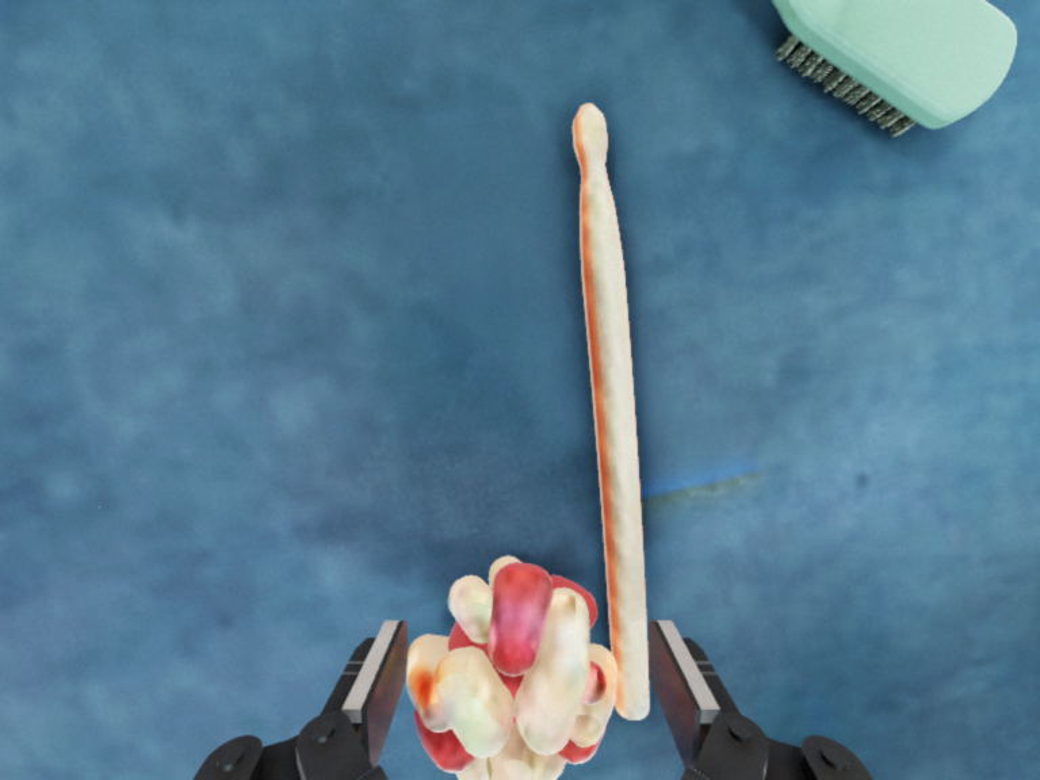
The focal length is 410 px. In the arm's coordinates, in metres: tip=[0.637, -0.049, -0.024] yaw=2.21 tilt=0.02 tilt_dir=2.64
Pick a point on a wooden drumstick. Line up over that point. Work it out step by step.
Wooden drumstick: pixel (629, 593)
Going straight down, the gripper lands at: (527, 622)
Offset right in the image ≈ 0.040 m
Offset up in the image ≈ 0.008 m
Image right, in the arm's axes = (cos(yaw), sin(yaw)) = (cos(2.21), sin(2.21)) = (-0.597, 0.803)
Image up, in the arm's axes = (-sin(yaw), cos(yaw)) = (-0.803, -0.597)
Move = offset right · image right + offset up · image up = 0.040 · (-0.597, 0.803) + 0.008 · (-0.803, -0.597) = (-0.030, 0.027) m
Target = tip + move = (0.637, -0.049) + (-0.030, 0.027) = (0.607, -0.022) m
Length of the move = √((-0.030)² + 0.027²) = 0.040 m
Lined up to begin with (within 0.02 m)? 0.040 ≥ 0.02, so no
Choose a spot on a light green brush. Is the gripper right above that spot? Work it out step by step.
Light green brush: pixel (891, 38)
Going straight down, the gripper lands at: (527, 622)
Offset right in the image ≈ 0.118 m
Offset up in the image ≈ 0.203 m
Image right, in the arm's axes = (cos(yaw), sin(yaw)) = (cos(2.21), sin(2.21)) = (-0.597, 0.803)
Image up, in the arm's axes = (-sin(yaw), cos(yaw)) = (-0.803, -0.597)
Move = offset right · image right + offset up · image up = 0.118 · (-0.597, 0.803) + 0.203 · (-0.803, -0.597) = (-0.233, -0.026) m
Target = tip + move = (0.637, -0.049) + (-0.233, -0.026) = (0.404, -0.075) m
Length of the move = √((-0.233)² + (-0.026)²) = 0.234 m
Lined up (within 0.02 m)? 0.234 ≥ 0.02, so no
